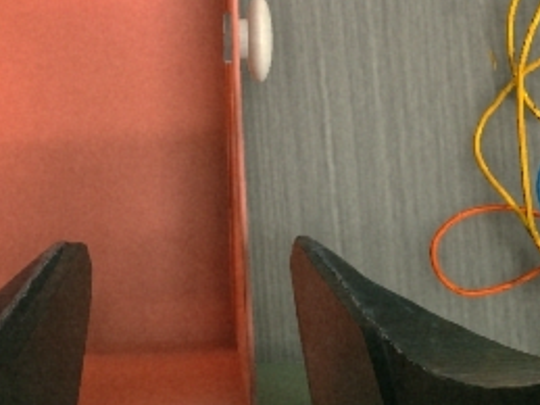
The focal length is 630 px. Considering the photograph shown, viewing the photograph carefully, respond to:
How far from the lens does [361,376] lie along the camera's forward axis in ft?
0.303

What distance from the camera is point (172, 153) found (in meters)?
0.200

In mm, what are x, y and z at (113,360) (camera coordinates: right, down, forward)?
(-45, 45, 182)

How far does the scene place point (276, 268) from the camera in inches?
8.10

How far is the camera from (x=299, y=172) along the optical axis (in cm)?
20.5

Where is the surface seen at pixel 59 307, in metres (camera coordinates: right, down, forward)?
(-0.039, 0.019, 0.115)

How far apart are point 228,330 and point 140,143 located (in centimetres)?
6.5

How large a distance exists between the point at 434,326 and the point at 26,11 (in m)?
0.165

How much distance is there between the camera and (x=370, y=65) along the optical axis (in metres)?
0.205

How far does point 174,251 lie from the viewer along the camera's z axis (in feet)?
0.657

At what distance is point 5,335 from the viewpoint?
0.093 meters

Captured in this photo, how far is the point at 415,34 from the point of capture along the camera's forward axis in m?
0.205

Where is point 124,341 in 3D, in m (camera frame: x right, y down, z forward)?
(-0.045, 0.042, 0.193)

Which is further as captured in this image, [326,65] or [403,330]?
[326,65]

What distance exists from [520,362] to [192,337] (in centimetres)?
13.4

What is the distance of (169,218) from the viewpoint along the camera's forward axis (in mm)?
200

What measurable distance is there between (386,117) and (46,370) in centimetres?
13.7

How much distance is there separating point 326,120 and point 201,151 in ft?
0.138

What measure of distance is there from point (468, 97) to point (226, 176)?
8.3cm
